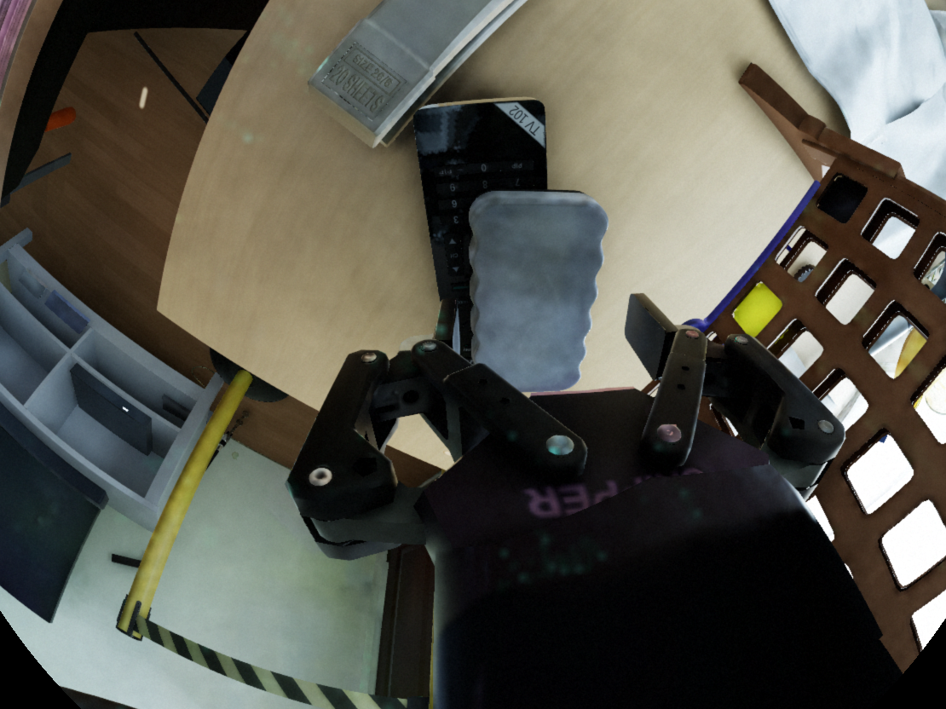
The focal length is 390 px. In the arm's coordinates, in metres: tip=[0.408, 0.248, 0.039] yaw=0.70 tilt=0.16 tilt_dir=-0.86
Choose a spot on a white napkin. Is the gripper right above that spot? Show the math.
White napkin: pixel (836, 56)
Going straight down, the gripper lands at: (538, 292)
Offset right in the picture ≈ 0.184 m
Offset up in the picture ≈ 0.143 m
Picture right, in the arm's axes = (cos(yaw), sin(yaw)) = (cos(0.70), sin(0.70)) = (0.765, 0.644)
Picture up, in the arm's axes = (-sin(yaw), cos(yaw)) = (-0.644, 0.765)
Move = offset right × picture right + offset up × picture up = 0.184 × (0.765, 0.644) + 0.143 × (-0.644, 0.765) = (0.049, 0.228) m
Goal = tip + move = (0.408, 0.248) + (0.049, 0.228) = (0.457, 0.476) m
Length of the move = √(0.049² + 0.228²) = 0.233 m
Lined up (within 0.02 m)? 0.233 ≥ 0.02, so no
